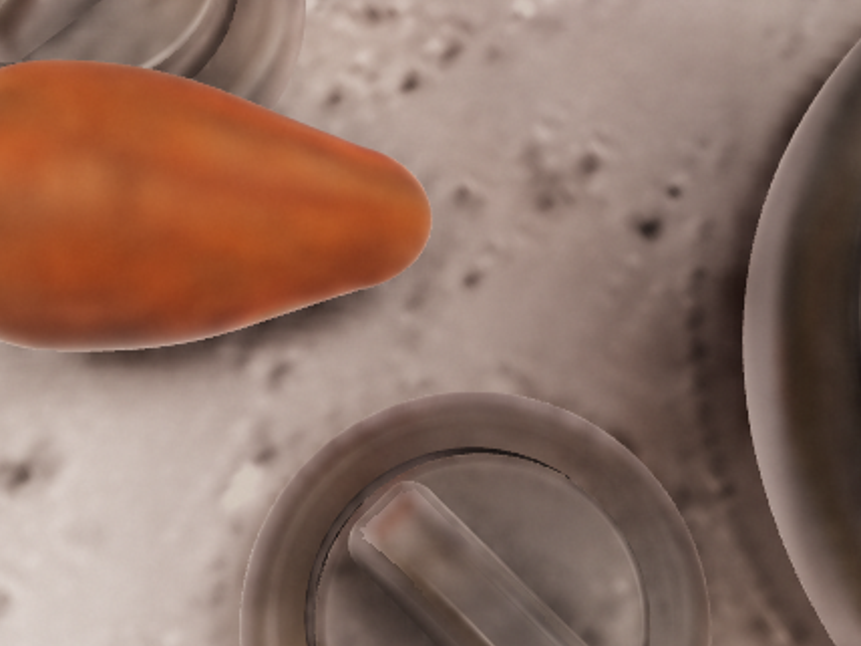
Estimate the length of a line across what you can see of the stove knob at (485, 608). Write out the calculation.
Physical size ≈ 3.6 cm
Edge pixels: (315, 608), (649, 608)
Apparent size = 649 − 315 = 334 px
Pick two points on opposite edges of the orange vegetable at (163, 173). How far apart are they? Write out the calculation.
Physical size ≈ 3.0 cm
Edge pixels: (163, 72), (163, 345)
Apparent size = 345 − 72 = 273 px
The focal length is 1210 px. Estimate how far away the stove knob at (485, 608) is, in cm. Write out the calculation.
Distance from the camera = focal length × physical size ÷ apparent size = 1210 × 3.6 ÷ 334 = 13.0 cm
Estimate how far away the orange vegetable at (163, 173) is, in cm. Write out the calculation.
Distance from the camera = focal length × physical size ÷ apparent size = 1210 × 3.0 ÷ 273 = 13.3 cm
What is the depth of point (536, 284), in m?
0.153
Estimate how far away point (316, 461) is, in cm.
14.3
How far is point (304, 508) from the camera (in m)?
0.141
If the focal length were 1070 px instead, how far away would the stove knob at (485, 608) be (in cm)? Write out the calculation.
Distance from the camera = focal length × physical size ÷ apparent size = 1070 × 3.6 ÷ 334 = 11.5 cm
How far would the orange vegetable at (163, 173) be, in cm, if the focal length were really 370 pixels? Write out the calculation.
Distance from the camera = focal length × physical size ÷ apparent size = 370 × 3.0 ÷ 273 = 4.1 cm
